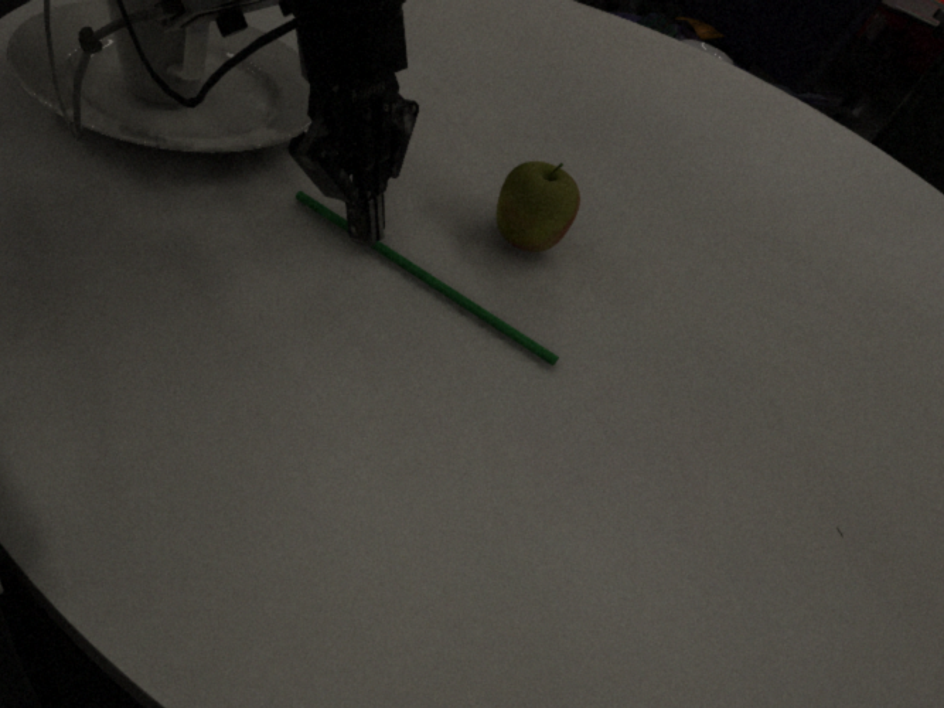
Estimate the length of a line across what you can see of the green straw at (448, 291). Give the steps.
Real span ≈ 16.9 cm
Endpoints: (375, 244), (556, 361)
Apparent span = √((556 - 375)² + (361 - 244)²) = 216 px
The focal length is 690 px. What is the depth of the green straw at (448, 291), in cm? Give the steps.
Distance = focal length × real span / apparent span = 690 × 16.9 / 216 = 54.0 cm
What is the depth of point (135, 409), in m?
0.394
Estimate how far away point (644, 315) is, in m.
0.584
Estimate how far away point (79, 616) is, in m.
0.315
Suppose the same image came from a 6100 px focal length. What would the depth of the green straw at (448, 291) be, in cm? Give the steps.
Distance = focal length × real span / apparent span = 6100 × 16.9 / 216 = 477.3 cm
